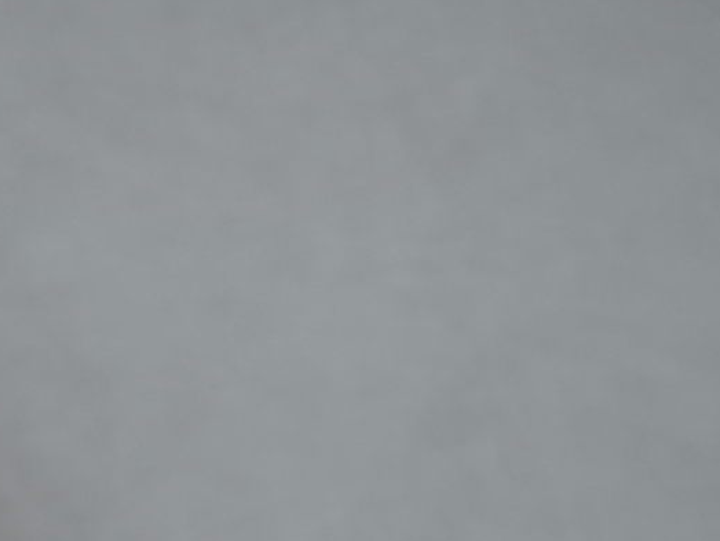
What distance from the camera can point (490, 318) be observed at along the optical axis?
1.873 feet

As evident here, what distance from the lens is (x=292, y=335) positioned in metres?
0.565

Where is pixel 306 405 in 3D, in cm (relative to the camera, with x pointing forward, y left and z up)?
(55.6, 0.6, -1.6)

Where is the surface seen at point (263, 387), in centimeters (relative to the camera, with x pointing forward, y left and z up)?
(55.8, 1.2, -1.4)

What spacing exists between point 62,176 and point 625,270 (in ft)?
0.235

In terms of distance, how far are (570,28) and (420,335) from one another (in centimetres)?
6.4

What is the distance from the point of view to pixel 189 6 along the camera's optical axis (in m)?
0.608

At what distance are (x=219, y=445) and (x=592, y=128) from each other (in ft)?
0.256

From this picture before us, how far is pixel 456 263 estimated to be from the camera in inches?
22.73

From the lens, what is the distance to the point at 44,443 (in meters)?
0.547

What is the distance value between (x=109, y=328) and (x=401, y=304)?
0.037m

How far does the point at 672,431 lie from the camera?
56.0cm

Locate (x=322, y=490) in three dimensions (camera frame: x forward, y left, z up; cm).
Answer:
(54.6, 0.4, -2.6)

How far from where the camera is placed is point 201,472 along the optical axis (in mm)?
546

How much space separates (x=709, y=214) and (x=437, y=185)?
35mm

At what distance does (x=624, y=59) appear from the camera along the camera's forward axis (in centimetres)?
60.9

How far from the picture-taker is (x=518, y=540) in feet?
1.785
